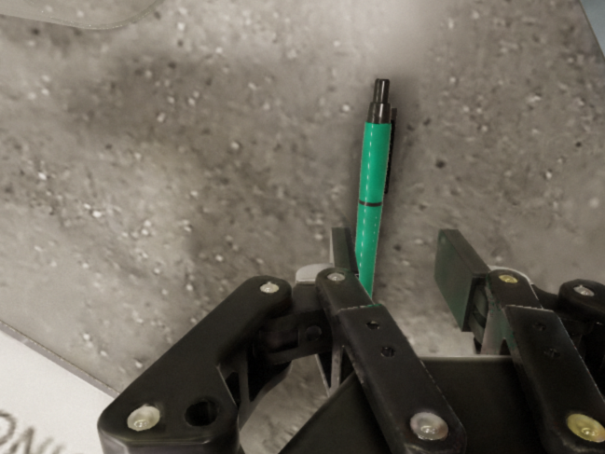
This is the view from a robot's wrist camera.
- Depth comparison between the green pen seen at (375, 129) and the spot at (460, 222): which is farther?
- the spot at (460, 222)
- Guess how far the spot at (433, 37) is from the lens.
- Around 7.2 inches.
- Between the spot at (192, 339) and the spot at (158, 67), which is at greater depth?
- The spot at (158, 67).
